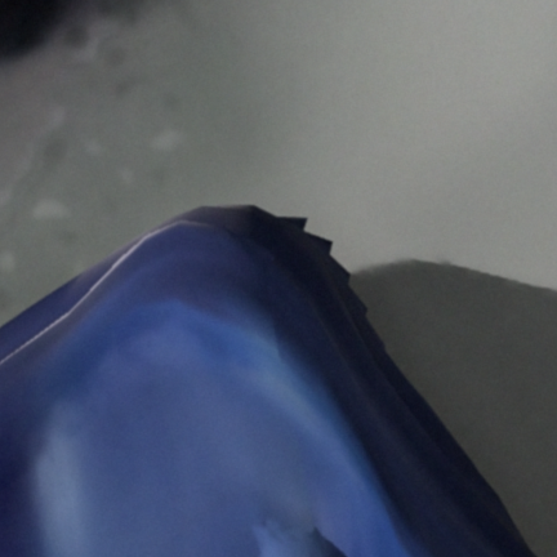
distance from point (298, 405) to point (75, 338) (millimeters) = 37
point (38, 369) z distance from camera (millimeters) = 125
point (75, 338) observed depth (millimeters) = 123
point (298, 405) distance from viewpoint (millimeters) = 110
Euclidean point (232, 508)–point (199, 352) (millimeters) = 24
depth at point (232, 508) (millimeters) = 116
